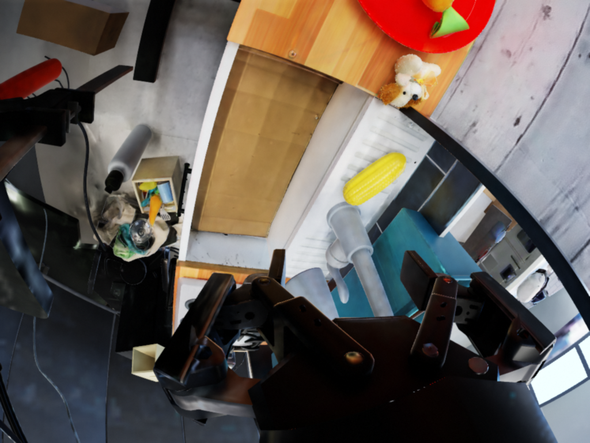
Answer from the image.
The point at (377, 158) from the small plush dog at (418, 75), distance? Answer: 11.9 cm
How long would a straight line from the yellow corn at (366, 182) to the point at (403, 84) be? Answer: 12.4 cm
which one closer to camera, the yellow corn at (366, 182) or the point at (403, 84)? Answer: the point at (403, 84)
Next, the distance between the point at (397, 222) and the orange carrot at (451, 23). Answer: 23.7 cm
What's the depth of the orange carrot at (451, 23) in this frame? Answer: 16.9 cm
